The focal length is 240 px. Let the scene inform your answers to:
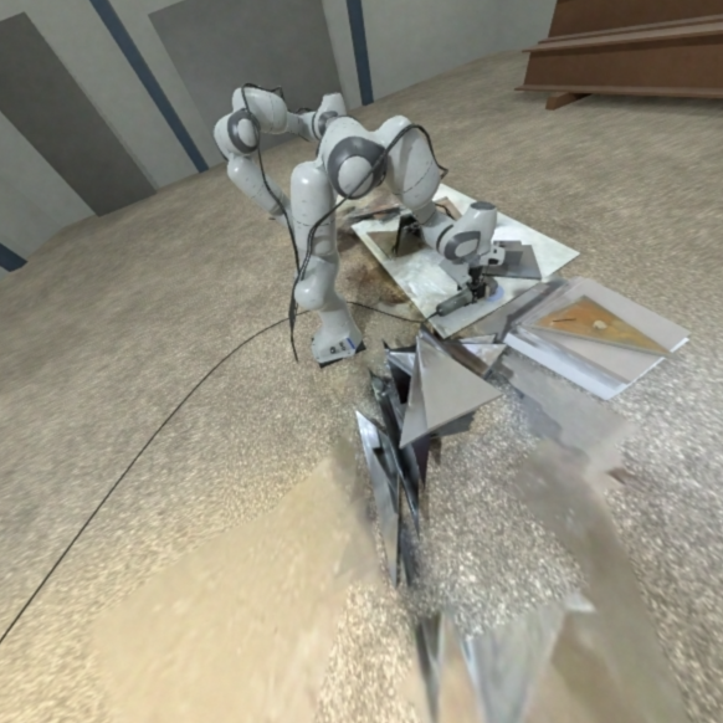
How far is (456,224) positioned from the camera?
2.233 feet

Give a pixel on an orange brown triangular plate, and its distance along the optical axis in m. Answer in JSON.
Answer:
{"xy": [584, 306], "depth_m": 0.722}

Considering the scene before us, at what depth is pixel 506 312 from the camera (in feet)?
2.971

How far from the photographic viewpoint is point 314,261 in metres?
0.704

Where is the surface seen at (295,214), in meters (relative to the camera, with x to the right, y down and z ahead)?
(-0.160, -0.353, 0.550)

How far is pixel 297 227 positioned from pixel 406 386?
1.705 feet

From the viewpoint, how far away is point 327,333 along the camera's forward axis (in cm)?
91.5

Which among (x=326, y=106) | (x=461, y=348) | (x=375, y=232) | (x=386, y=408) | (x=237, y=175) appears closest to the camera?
(x=461, y=348)

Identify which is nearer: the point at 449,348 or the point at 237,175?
the point at 449,348

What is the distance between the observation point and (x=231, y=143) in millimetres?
744

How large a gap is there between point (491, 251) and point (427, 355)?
420 millimetres

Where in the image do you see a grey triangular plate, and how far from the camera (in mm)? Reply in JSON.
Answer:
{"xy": [449, 399], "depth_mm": 585}

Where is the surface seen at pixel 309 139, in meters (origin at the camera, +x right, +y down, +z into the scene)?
(-0.232, -0.998, 1.015)

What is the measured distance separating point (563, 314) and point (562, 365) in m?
0.151

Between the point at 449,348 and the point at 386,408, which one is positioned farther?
the point at 386,408

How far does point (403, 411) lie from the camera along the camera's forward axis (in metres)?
0.636

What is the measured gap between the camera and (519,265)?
1.021 meters

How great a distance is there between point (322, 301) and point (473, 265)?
0.511 m

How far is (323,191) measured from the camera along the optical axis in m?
0.507
